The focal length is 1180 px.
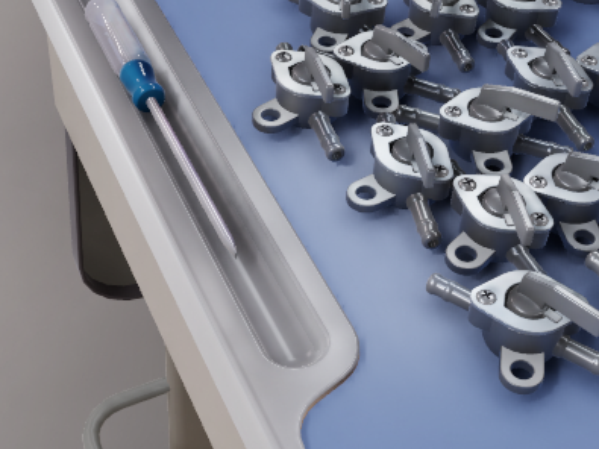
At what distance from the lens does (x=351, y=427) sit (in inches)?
11.40

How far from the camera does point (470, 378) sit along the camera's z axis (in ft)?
0.990

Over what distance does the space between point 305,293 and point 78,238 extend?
39.3 cm

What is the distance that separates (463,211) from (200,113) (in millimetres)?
92

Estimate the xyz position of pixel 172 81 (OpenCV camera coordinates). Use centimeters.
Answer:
(-4.1, -4.7, 38.4)

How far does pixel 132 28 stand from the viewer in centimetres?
40.8

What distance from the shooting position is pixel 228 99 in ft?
1.242

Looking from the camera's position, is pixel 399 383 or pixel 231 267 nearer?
pixel 399 383

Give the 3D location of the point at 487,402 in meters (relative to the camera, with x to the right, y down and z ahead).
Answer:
(0.047, 0.045, 0.297)

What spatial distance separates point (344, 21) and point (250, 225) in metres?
0.092

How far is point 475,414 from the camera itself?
29.4cm

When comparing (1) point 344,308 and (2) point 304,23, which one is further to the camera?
(2) point 304,23

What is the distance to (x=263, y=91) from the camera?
0.382m

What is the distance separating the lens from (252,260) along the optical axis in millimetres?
333

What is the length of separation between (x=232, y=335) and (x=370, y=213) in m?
0.063

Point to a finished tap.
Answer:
(416, 181)

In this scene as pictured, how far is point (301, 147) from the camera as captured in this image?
0.363m

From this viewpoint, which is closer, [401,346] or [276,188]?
[401,346]
